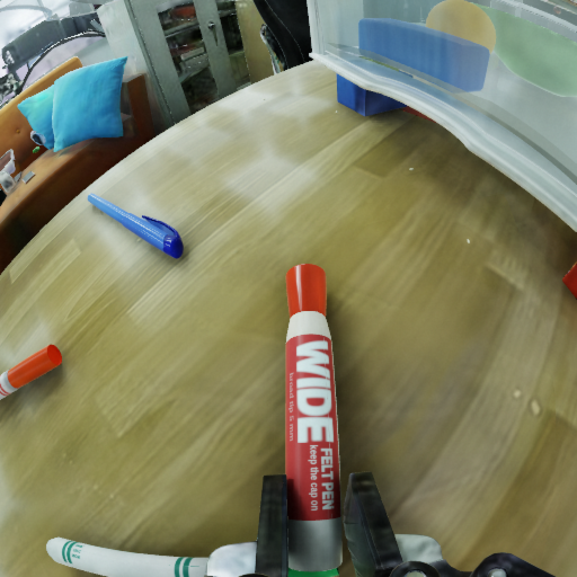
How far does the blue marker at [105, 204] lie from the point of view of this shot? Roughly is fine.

0.19m

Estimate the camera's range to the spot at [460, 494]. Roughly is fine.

0.08m

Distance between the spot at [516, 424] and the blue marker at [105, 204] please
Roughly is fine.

0.29m

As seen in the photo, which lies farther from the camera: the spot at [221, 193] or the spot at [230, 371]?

The spot at [221, 193]

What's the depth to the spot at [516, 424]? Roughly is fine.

0.09m

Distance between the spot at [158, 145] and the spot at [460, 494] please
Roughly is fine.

0.34m

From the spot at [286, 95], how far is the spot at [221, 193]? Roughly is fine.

0.17m

